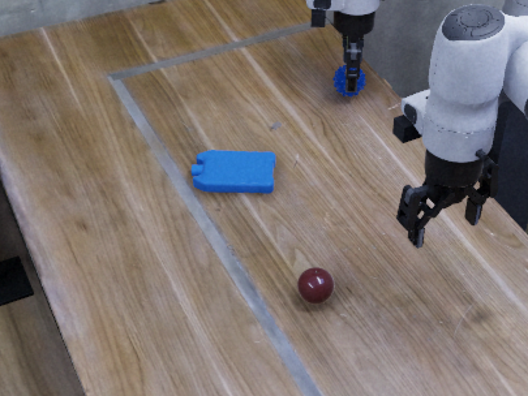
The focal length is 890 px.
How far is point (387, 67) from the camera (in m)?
2.387
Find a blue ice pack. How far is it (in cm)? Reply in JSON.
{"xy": [247, 179], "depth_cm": 148.1}
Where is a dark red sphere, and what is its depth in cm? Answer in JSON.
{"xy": [308, 283], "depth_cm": 128.9}
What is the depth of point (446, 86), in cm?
101.6
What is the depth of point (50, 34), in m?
1.800
